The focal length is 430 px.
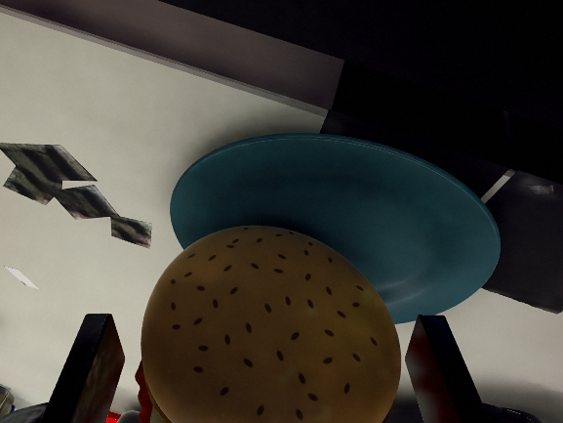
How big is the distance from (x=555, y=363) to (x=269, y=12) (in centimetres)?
86.6

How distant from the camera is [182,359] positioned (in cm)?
9.6

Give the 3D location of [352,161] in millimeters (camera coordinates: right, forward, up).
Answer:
(18, 109, 13)

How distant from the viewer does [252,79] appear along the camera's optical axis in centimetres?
11.4

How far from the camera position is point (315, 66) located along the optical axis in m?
0.123

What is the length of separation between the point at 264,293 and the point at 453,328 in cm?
11.0

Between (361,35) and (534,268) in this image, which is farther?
(361,35)

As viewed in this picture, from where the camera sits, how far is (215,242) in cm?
11.6

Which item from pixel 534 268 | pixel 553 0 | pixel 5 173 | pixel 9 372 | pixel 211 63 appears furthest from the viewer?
pixel 553 0

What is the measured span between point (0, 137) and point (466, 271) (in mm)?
168

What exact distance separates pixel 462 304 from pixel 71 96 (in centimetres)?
15.3

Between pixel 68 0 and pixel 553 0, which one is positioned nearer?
pixel 68 0

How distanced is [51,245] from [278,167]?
5.98 inches

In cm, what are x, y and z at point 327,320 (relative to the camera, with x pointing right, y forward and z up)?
(1.1, 10.0, -2.5)

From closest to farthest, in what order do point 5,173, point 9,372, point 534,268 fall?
1. point 534,268
2. point 5,173
3. point 9,372

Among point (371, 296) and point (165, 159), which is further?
point (165, 159)

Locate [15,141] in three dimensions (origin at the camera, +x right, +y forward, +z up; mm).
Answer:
(-98, 153, 26)

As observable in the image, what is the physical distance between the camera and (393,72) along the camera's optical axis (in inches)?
36.65

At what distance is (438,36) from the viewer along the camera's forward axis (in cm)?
85.3

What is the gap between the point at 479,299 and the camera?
15.9 centimetres

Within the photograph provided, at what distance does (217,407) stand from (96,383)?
3.5 cm

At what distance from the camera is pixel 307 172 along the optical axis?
12.0 cm

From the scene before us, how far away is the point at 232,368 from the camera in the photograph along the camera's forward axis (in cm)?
9.3
